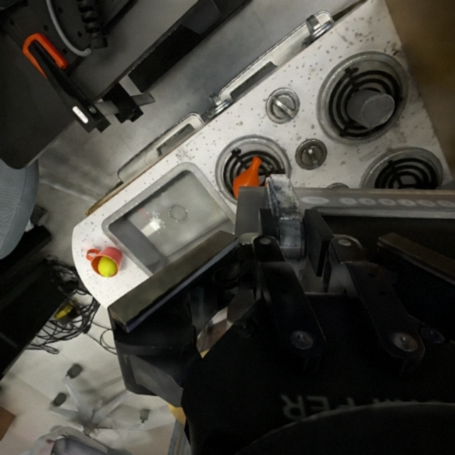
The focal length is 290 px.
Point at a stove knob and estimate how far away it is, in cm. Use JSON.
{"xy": [308, 155], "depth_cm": 48.6}
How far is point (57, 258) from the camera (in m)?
1.37
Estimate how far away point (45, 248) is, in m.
1.34
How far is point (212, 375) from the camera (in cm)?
7.0
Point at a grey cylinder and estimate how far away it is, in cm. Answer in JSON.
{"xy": [369, 104], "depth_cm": 38.3}
